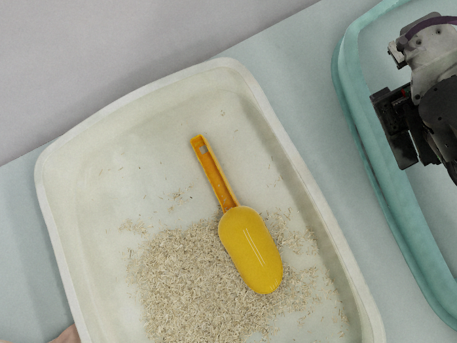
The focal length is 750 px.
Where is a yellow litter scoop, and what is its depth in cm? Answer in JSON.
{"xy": [264, 267], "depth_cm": 93.7}
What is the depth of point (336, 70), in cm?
103.3
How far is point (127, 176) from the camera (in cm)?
103.9
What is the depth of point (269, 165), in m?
1.004
